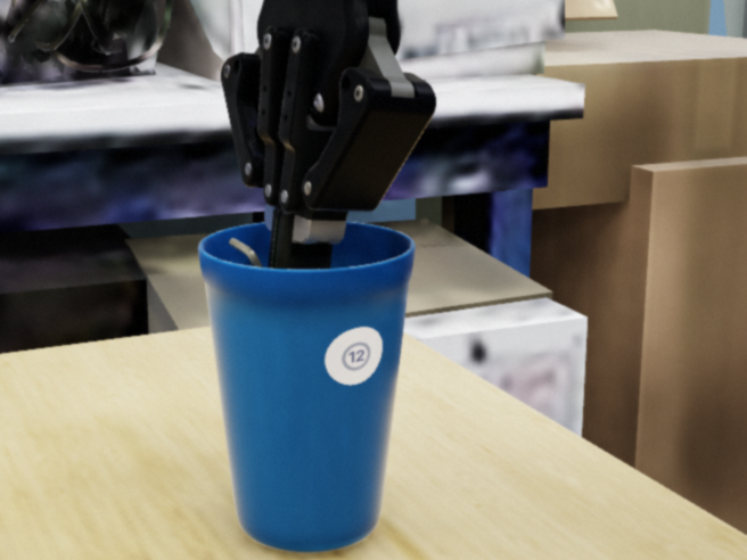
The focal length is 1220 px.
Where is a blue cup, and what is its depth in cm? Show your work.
Location: (296, 397)
Edge pixels: (218, 387), (395, 387)
Size in the image = 395 - 218 = 177 px
Actual size ≈ 6.9 cm
Distance = focal length × actual size / size in the image = 1220 × 6.9 / 177 = 47.6 cm
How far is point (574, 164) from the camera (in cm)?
133.4
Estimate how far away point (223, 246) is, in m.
0.500
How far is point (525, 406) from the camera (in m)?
0.636
